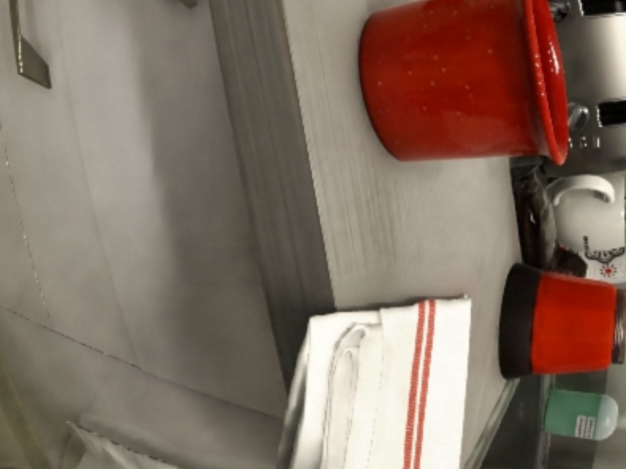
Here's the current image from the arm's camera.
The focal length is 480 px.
[request] The red mug at pixel (x=444, y=54) and the point at (x=84, y=119): which of them is farther from the lens?
[reply] The point at (x=84, y=119), it's more distant.
[request] Depth reading at the point at (x=146, y=282)?
[reply] Looks like 32 centimeters.
[request] closer one? the point at (x=404, y=254) / the point at (x=320, y=64)
[reply] The point at (x=320, y=64) is nearer the lens.
